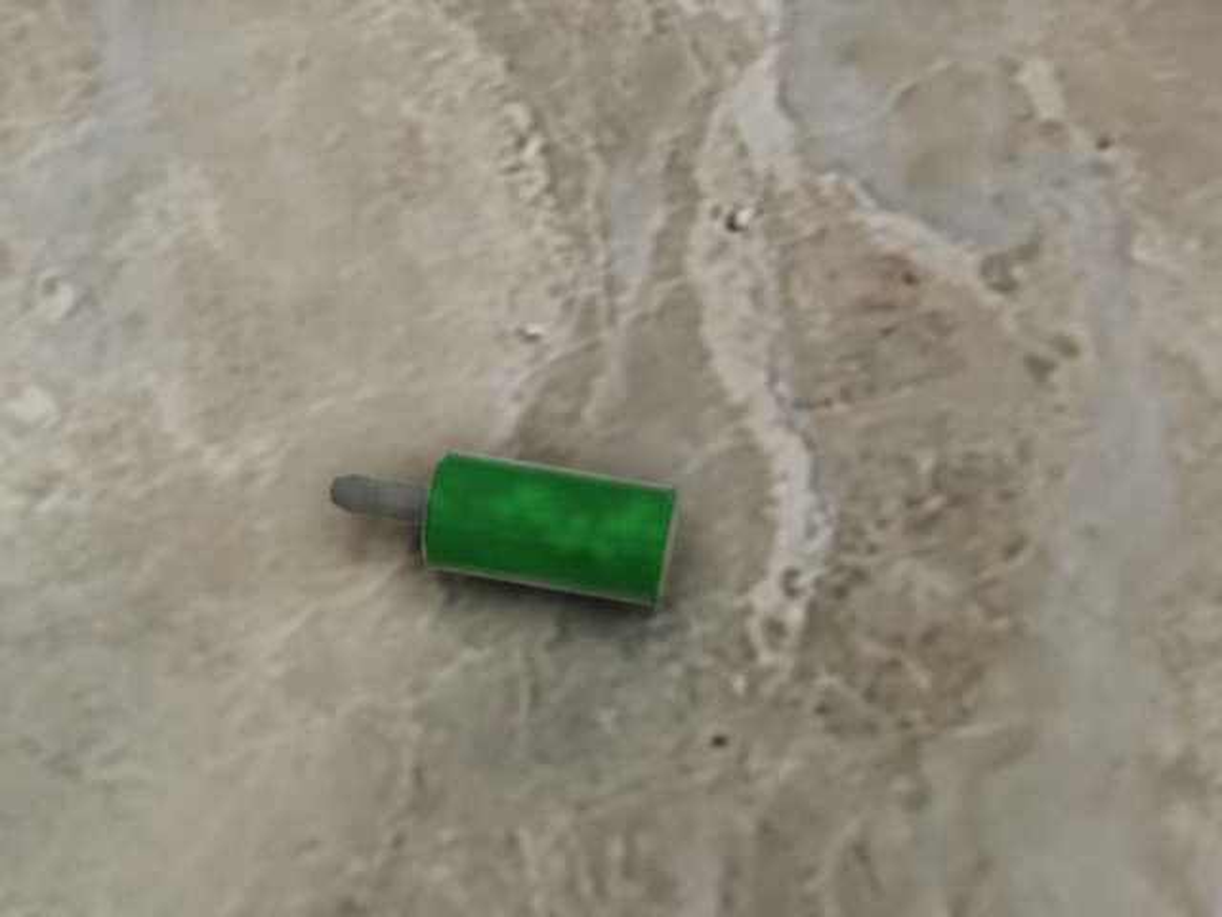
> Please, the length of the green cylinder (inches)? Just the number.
1.7
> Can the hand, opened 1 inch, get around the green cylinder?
Yes.
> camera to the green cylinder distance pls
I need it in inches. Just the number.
14.2
